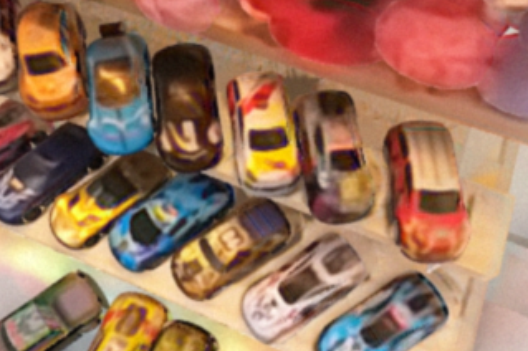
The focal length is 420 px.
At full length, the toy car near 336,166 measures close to 7 centimeters.
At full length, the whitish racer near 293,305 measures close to 6 centimeters.
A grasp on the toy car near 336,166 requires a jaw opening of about 3 centimeters.
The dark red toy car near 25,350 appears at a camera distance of 20 centimeters.
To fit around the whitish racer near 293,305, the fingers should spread 3 centimeters.
